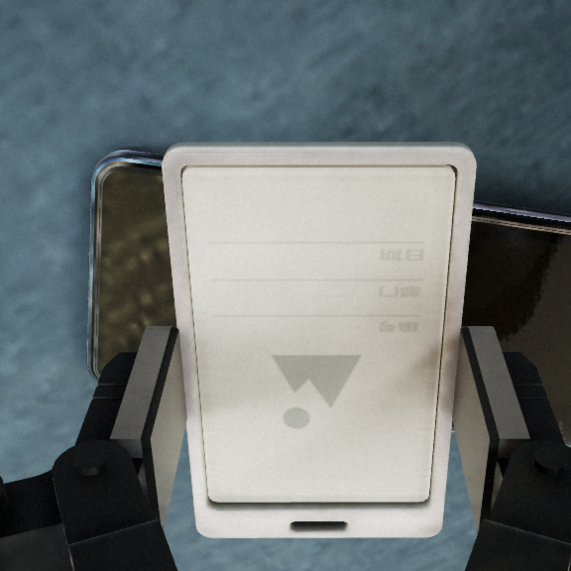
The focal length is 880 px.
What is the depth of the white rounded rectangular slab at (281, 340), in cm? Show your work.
True size ~ 5.5 cm
Opposite edges: (180, 340), (458, 340)
Size in the image = 458 - 180 = 278 px
Distance = focal length * true size / size in the image = 880 * 5.5 / 278 = 17.4 cm
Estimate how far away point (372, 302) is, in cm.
17.0
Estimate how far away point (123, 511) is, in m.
0.127
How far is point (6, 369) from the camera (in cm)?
26.6
